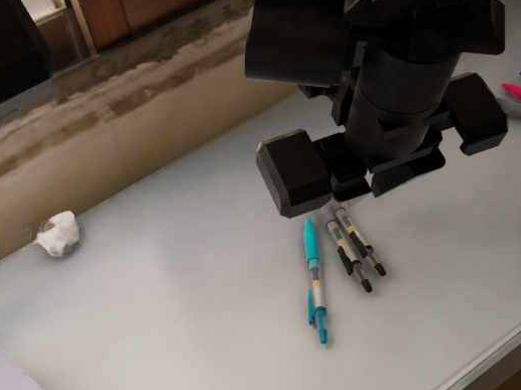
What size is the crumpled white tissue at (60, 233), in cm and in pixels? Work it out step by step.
Actual size ≈ 4.4 cm
Edges: (40, 244), (77, 226)
Size in the image = √((77 - 40)² + (244 - 226)²) = 41 px
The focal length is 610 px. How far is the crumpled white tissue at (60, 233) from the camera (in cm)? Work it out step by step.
Distance from the camera = focal length × actual size / size in the image = 610 × 4.4 / 41 = 65.5 cm
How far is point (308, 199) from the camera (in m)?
0.447
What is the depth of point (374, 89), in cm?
38.9
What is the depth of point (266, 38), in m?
0.367
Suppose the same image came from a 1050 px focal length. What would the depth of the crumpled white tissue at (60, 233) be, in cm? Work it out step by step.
Distance from the camera = focal length × actual size / size in the image = 1050 × 4.4 / 41 = 112.7 cm
